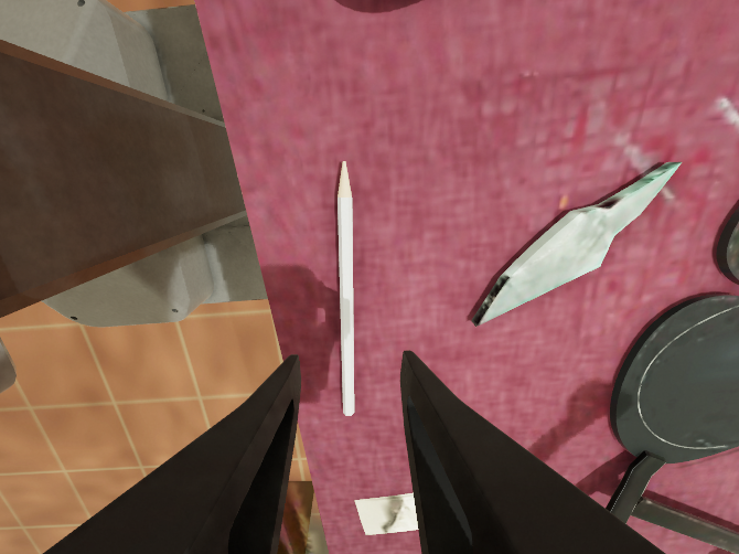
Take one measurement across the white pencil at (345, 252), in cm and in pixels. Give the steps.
Physical size ~ 12.7 cm
Edge pixels: (343, 161), (350, 415)
Apparent size = sqrt((350 - 343)**2 + (415 - 161)**2) = 254 px
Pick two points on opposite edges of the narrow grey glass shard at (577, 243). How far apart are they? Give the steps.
Physical size ~ 2.7 cm
Edge pixels: (558, 220), (597, 267)
Apparent size = sqrt((597 - 558)**2 + (267 - 220)**2) = 61 px
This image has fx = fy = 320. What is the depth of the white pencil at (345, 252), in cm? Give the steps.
Distance = focal length * physical size / apparent size = 320 * 12.7 / 254 = 16.0 cm
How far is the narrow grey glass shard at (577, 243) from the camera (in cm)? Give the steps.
Distance = focal length * physical size / apparent size = 320 * 2.7 / 61 = 14.2 cm
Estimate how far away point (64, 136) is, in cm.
17.3
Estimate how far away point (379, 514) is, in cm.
20.7
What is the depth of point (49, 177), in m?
0.16
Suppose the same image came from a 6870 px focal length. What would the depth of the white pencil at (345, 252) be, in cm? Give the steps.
Distance = focal length * physical size / apparent size = 6870 * 12.7 / 254 = 343.5 cm
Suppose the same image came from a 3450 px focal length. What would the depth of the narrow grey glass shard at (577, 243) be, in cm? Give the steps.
Distance = focal length * physical size / apparent size = 3450 * 2.7 / 61 = 152.7 cm
